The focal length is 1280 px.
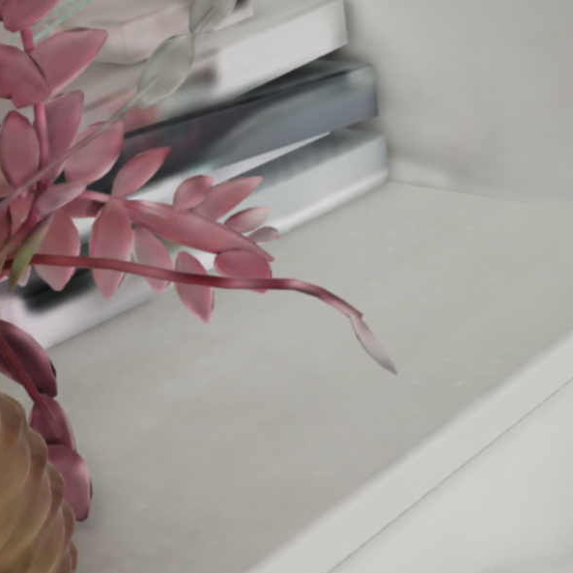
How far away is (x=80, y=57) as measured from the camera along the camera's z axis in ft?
1.13

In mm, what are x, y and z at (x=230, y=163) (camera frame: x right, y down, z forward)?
(-31, -69, 717)

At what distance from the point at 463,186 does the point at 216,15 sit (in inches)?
16.91

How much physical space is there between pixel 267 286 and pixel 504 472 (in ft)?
0.77

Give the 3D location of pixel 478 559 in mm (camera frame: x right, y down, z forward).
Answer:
(89, 127, 588)

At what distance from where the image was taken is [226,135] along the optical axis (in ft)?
2.33

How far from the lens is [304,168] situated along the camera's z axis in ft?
2.47

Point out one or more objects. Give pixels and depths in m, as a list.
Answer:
- artificial flowers (3, 345): 0.444 m

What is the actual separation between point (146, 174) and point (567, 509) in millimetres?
290

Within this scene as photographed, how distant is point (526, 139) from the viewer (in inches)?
28.41

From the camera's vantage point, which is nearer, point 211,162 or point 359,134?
point 211,162

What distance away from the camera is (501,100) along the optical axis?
72.3 centimetres

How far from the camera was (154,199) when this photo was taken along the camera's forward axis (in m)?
0.69

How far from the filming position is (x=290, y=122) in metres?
0.74

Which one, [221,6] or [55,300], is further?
[55,300]

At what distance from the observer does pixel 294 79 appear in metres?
0.75

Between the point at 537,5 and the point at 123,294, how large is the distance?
26.9 centimetres

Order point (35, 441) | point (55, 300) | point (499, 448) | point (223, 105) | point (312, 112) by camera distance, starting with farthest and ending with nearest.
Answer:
point (312, 112), point (223, 105), point (55, 300), point (499, 448), point (35, 441)
